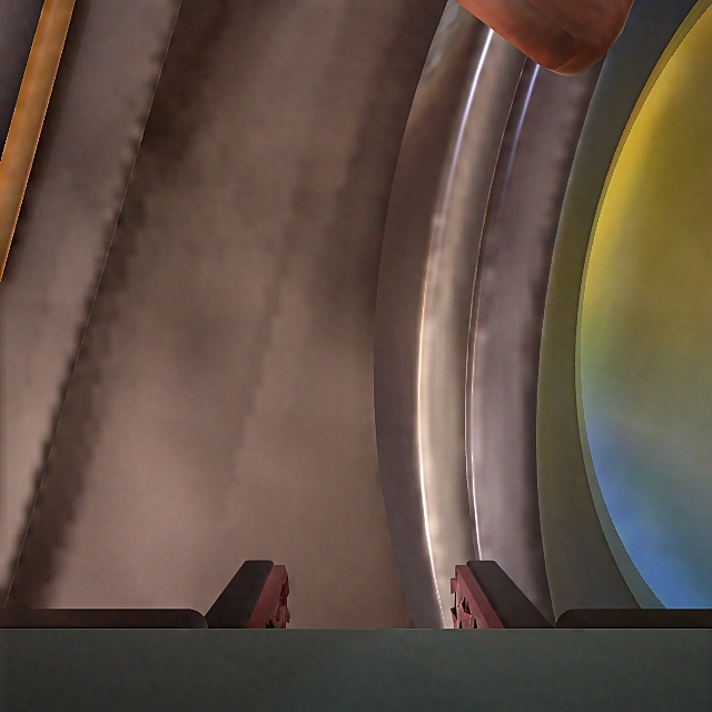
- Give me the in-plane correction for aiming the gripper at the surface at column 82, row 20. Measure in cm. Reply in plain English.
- To aim the arm at the surface at column 82, row 20, jog it 7.6 cm to the left and 13.8 cm up.
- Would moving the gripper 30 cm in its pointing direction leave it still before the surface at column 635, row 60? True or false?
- false
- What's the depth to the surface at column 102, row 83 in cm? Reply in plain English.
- From the lens, the surface at column 102, row 83 is about 23.1 cm away.
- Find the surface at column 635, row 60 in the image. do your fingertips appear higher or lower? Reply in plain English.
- The fingertips are lower in the image.
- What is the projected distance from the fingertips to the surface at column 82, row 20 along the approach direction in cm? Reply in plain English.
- Along the tool axis, the surface at column 82, row 20 sits beyond the tool tip by 7.3 cm.
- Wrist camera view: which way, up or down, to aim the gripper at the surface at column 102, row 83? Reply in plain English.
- To point right at the surface at column 102, row 83, the image-frame shift for the gripper is up.
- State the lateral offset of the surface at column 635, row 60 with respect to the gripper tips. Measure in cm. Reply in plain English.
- In the left-right direction, the surface at column 635, row 60 is displaced from the claw by 11.1 cm to the right.
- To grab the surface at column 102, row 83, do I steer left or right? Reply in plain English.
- The lateral correction needed for the surface at column 102, row 83 is to the left.
